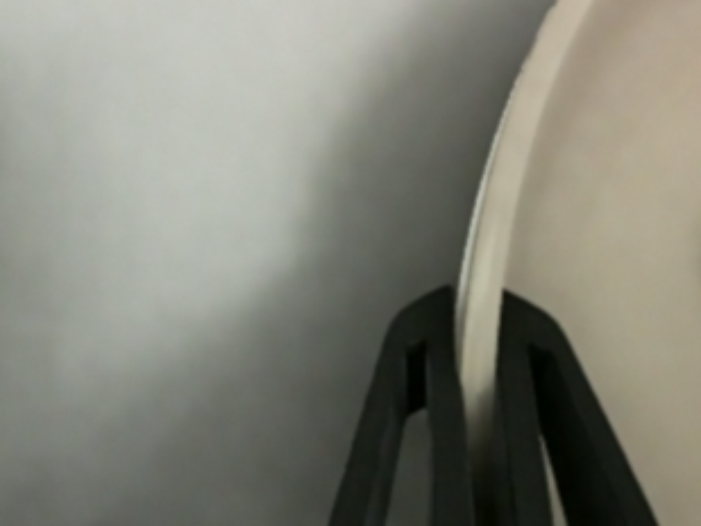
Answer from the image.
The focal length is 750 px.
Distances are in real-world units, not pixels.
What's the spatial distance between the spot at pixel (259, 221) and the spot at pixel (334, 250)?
1.4cm.

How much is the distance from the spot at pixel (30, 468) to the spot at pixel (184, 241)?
4.8cm.

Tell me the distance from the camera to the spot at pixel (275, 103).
13.3cm.

